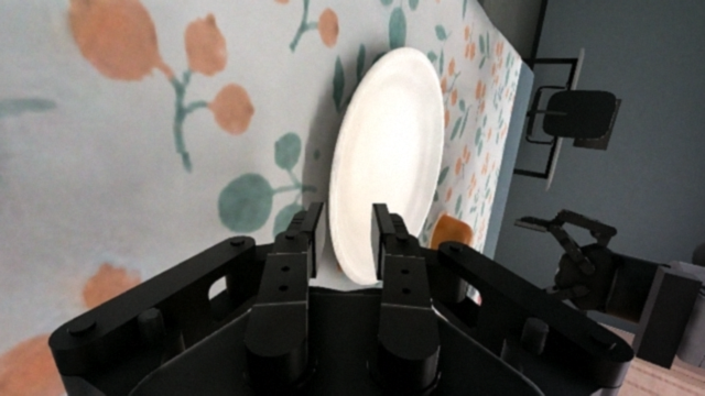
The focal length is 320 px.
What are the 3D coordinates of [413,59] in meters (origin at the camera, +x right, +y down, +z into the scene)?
(0.049, -0.112, 0.258)

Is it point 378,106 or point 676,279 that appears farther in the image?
point 676,279

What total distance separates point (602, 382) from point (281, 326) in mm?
71

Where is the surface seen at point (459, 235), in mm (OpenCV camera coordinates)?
(152, 54, 450)

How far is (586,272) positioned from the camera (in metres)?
0.377

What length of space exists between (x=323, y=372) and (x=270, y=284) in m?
0.027

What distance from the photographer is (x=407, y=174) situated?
0.329 meters

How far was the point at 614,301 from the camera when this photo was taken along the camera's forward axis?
35.2cm

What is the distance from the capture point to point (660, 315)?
0.300m

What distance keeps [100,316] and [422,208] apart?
318mm

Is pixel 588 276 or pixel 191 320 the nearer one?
pixel 191 320

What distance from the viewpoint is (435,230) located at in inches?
18.19

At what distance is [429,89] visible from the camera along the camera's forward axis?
1.003ft

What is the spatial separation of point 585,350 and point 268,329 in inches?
2.73

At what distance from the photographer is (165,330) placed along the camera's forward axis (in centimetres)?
8.3

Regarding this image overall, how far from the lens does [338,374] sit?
64mm

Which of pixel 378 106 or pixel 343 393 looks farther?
pixel 378 106

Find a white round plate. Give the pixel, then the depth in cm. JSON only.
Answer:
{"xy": [405, 154], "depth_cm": 31.6}
